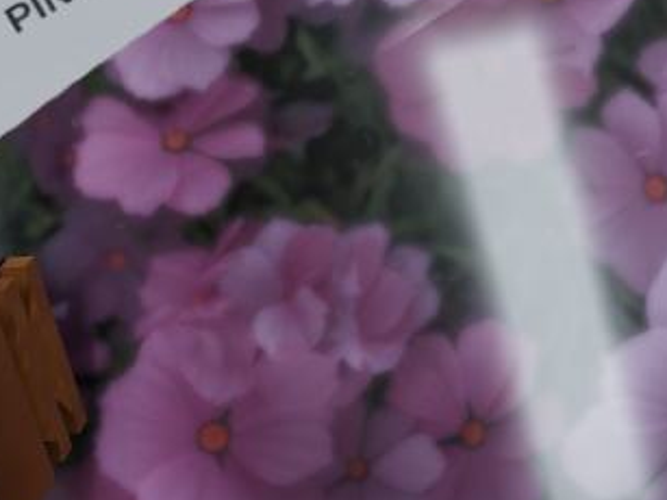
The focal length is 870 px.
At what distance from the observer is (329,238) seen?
82mm

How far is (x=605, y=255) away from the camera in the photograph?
3.05 inches

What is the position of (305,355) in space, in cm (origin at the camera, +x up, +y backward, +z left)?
(-1.0, -8.0, 0.2)

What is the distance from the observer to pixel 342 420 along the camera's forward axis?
0.079 m

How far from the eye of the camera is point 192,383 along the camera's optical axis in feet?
0.267

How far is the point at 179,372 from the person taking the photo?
8.2 centimetres

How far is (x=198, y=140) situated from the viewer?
85mm

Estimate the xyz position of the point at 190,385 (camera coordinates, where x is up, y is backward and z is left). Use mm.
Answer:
(-13, -81, 13)

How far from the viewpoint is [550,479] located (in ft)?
0.245

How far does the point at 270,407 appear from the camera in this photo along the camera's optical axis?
0.080 metres

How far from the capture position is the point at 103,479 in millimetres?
81
